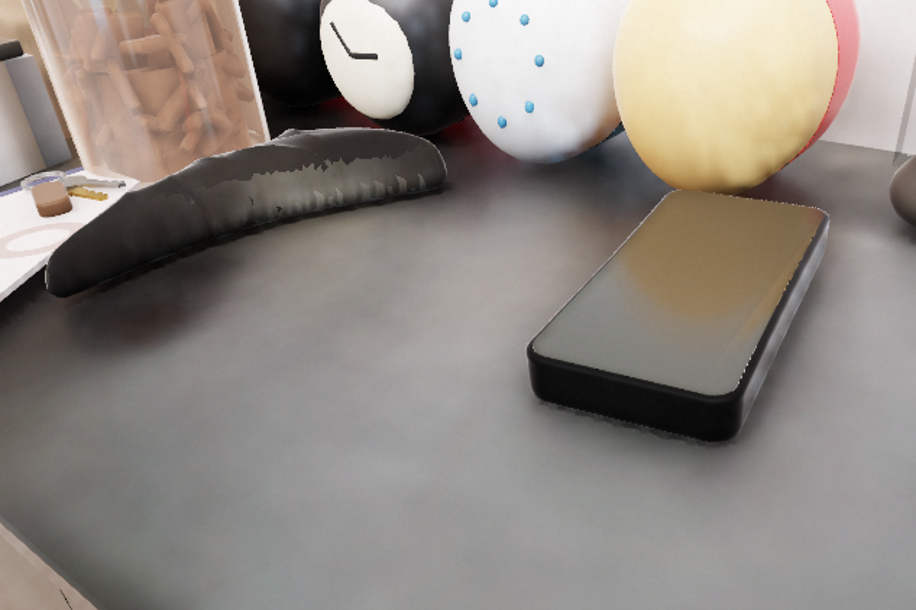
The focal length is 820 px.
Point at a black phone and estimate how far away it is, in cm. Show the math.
Position in the image: (738, 279)
Opposite edges: (600, 266), (776, 349)
Span in the image = √((776 - 600)² + (349 - 266)²) = 195 px
Real span ≈ 7.5 cm
Depth = focal length · real span / span in the image = 820 · 7.5 / 195 = 31.5 cm
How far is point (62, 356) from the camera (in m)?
0.336
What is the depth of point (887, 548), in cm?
22.0
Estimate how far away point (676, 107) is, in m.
0.366
